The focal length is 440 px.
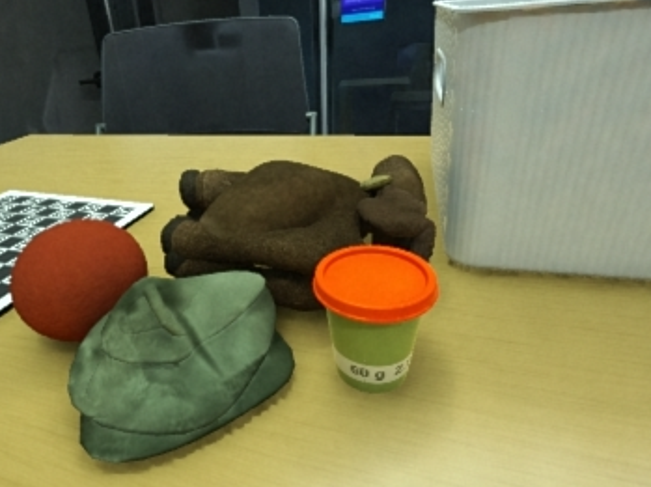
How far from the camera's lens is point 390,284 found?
20.7 centimetres

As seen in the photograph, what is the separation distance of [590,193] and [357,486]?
211 mm

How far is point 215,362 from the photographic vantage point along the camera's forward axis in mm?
205

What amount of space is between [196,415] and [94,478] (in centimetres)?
5.0

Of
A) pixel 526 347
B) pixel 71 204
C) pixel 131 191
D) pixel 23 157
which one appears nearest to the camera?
pixel 526 347

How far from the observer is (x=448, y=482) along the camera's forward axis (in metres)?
0.185

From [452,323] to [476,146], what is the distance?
0.345ft

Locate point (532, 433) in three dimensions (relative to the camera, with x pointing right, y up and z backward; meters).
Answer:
(0.085, -0.081, -0.207)

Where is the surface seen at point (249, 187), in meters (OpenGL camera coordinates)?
(-0.047, 0.032, -0.247)

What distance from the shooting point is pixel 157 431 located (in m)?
0.184

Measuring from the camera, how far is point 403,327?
200 millimetres

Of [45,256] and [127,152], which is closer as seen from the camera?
[45,256]

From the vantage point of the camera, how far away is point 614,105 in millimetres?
255

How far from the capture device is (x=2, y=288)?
11.36 inches

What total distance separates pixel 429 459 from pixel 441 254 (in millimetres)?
175

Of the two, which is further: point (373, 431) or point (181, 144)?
point (181, 144)

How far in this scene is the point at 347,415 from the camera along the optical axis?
21.1 cm
